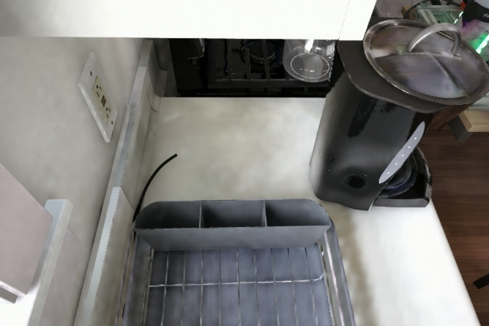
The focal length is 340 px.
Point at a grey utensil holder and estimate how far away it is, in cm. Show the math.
Location: (229, 229)
Endpoints: (134, 226), (330, 222)
Size in the image = sqrt((330 - 134)**2 + (226 - 222)**2) = 196 px
Physical size ~ 30.8 cm
Distance from the camera = focal length * physical size / size in the image = 340 * 30.8 / 196 = 53.4 cm
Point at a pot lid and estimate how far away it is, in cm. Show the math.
Location: (433, 49)
Endpoints: (366, 56), (488, 67)
Size in the image = sqrt((488 - 366)**2 + (67 - 56)**2) = 122 px
Physical size ~ 19.1 cm
Distance from the camera = focal length * physical size / size in the image = 340 * 19.1 / 122 = 53.2 cm
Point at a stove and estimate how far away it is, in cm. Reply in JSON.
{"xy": [226, 83], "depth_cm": 87.3}
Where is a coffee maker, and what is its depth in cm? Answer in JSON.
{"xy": [360, 110], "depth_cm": 49.2}
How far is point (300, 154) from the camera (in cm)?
78.2
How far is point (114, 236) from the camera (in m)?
0.580
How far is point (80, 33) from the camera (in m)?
0.255
